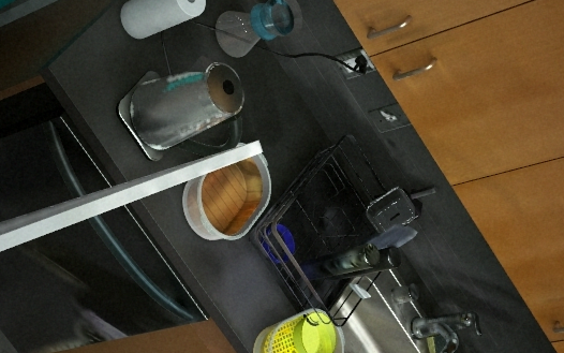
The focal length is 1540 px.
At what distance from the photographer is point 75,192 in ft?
11.013

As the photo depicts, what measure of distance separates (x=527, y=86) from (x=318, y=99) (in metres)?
0.824

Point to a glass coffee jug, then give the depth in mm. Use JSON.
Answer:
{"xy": [229, 29], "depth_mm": 3618}

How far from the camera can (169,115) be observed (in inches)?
130.60

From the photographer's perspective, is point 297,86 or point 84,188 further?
point 297,86

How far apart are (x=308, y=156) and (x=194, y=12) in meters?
0.602

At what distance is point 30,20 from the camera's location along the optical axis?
400.3cm

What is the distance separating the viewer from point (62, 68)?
129.52 inches

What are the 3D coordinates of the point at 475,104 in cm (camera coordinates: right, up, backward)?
(40.0, 14.9, -317.0)

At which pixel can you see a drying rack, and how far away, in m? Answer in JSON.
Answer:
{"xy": [336, 221], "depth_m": 3.799}

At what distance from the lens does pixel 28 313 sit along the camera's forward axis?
3.836 metres

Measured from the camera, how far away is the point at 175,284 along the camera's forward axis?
11.395ft

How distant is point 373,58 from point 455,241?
2.629 feet

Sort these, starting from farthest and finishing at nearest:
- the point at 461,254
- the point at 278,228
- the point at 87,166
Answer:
the point at 461,254 → the point at 278,228 → the point at 87,166

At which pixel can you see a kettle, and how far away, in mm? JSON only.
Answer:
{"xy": [164, 105], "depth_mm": 3319}

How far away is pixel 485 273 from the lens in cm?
388.5

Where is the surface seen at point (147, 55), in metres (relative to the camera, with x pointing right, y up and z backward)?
(-0.305, 0.274, -3.475)

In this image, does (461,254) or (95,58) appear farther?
(461,254)

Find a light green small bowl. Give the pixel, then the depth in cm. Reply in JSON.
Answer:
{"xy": [322, 335], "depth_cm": 364.3}

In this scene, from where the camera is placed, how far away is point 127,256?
3.411m

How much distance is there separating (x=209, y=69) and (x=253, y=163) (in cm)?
37.3
